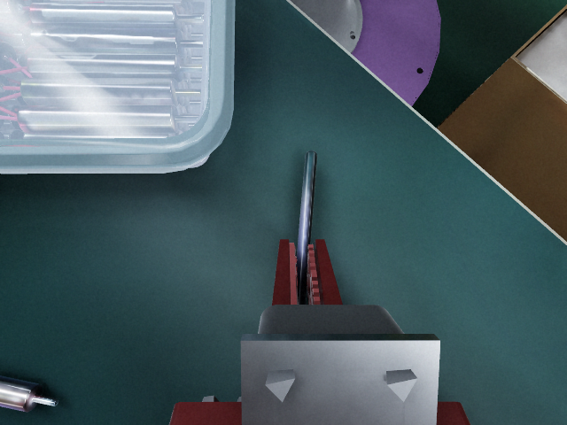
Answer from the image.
Between the spot at <465, 338> and the clear tray at <75, 171>, what's the distance, in millimeters? Say it as you would aloud.

One hundred eighty millimetres.

Between the silver cylinder at <17, 390> and the spot at <547, 96>, what's the distance, in millimeters? Say it as you would aloud.

Six hundred fifty-one millimetres.

Between the spot at <240, 135> and the spot at <504, 290>, what's the distance, in millimeters? Say it as you would aloud.

One hundred fifty-one millimetres.

Between the spot at <522, 131> and the spot at <503, 291>, what's the distance, in millimeters? Say it as you would aloud.

Four hundred ninety-three millimetres.

Give the depth of the silver cylinder at <17, 390> relative to the camera. (in millimeters) Say it as you would aloud.

One hundred fifty-three millimetres.

Are the camera and the clear tray at <75, 171> less than 240 millimetres apart? Return a boolean.

True

Please report the distance between the lens and the spot at <522, 131>. (in millimeters) Say it as you would aloud.

Five hundred fifty-two millimetres.

